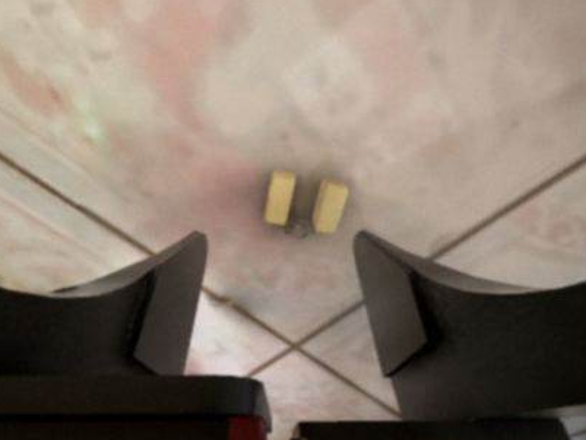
**What distance separates the pale yellow twin blocks at (274,214) from the camera?
(A) 17.0 centimeters
(B) 37.0 centimeters**
A

**Tell me the distance between the camera and the point at (528,437).
(A) 10.4 centimeters
(B) 4.4 centimeters
(C) 6.8 centimeters
(D) 16.1 centimeters**
C

**Which one is deeper in the image, the point at (200,271) or the point at (111,339)?
(A) the point at (200,271)
(B) the point at (111,339)**
A

**From where this photo was taken, how far away is the point at (471,328)?
(A) 11.2 centimeters
(B) 6.7 centimeters**
B

**What's the camera depth reading for the point at (389,262)?
(A) 7.4 centimeters
(B) 10.4 centimeters**
B

**Please tell me the depth of the point at (420,370) as seen from the camera.
(A) 14.9 centimeters
(B) 24.0 centimeters
(C) 9.3 centimeters**
C

**Let me know the depth of the point at (389,367).
(A) 19.5 centimeters
(B) 11.0 centimeters**
B

